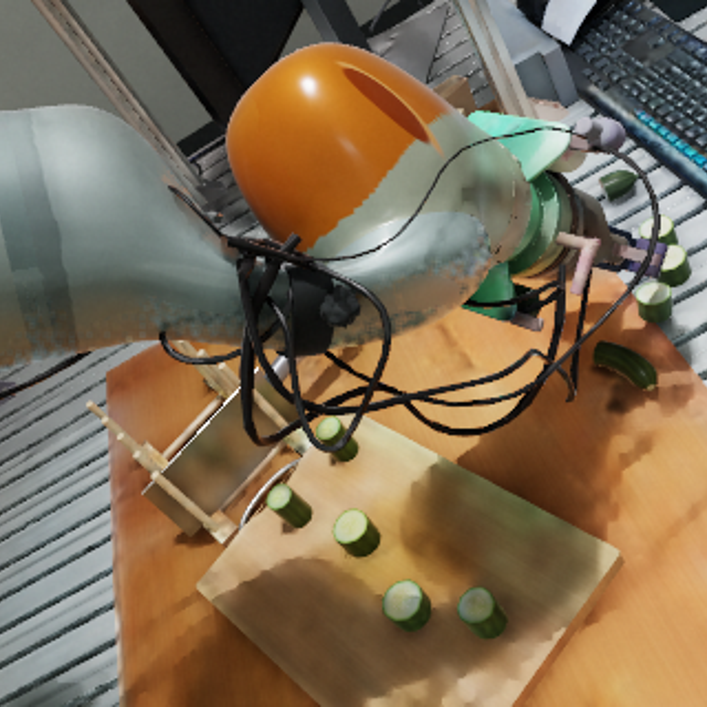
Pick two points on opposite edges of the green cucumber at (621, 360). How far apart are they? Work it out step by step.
Physical size ≈ 6.4 cm
Edges: (595, 346), (658, 381)
Apparent size = √((658 - 595)² + (381 - 346)²) = 72 px
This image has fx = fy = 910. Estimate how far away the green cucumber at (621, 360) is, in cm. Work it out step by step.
Depth = focal length · physical size / apparent size = 910 · 6.4 / 72 = 80.9 cm
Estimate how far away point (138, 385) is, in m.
1.166
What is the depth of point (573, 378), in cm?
66.9
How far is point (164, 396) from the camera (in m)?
1.123
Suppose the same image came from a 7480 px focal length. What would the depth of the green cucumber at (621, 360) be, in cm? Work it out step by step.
Depth = focal length · physical size / apparent size = 7480 · 6.4 / 72 = 664.9 cm
